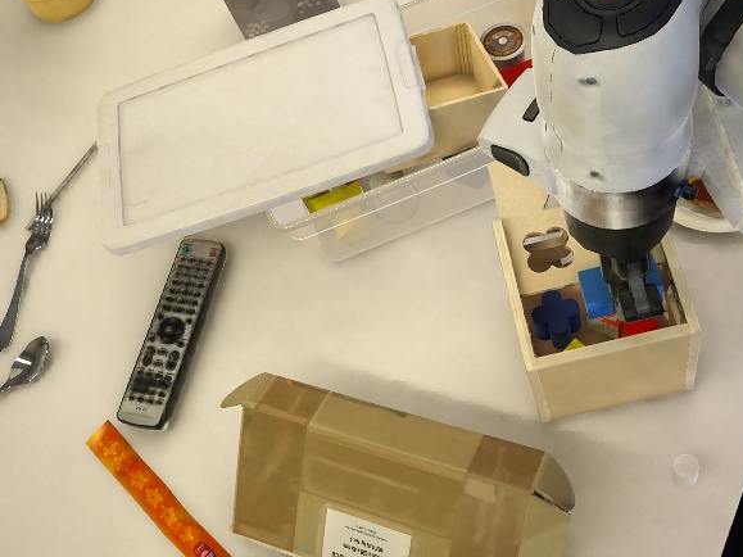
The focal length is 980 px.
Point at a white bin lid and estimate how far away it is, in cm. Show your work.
Location: (247, 149)
Edge pixels: (99, 179), (420, 68)
Apparent size = sqrt((420 - 99)^2 + (179 - 68)^2) = 340 px
True size: about 33.6 cm
Depth = focal length * true size / apparent size = 980 * 33.6 / 340 = 96.8 cm
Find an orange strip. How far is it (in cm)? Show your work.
Location: (166, 503)
Edge pixels: (144, 510), (169, 488)
Apparent size = sqrt((169 - 144)^2 + (510 - 488)^2) = 33 px
True size: about 3.0 cm
Depth = focal length * true size / apparent size = 980 * 3.0 / 33 = 89.1 cm
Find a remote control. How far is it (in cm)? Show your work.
Location: (168, 359)
Edge pixels: (139, 428), (209, 240)
Apparent size = sqrt((209 - 139)^2 + (428 - 240)^2) = 201 px
True size: about 20.4 cm
Depth = focal length * true size / apparent size = 980 * 20.4 / 201 = 99.5 cm
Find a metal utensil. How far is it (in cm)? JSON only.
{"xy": [12, 321], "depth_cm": 105.1}
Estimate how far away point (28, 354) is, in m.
1.023
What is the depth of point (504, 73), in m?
1.016
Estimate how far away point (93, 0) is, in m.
1.242
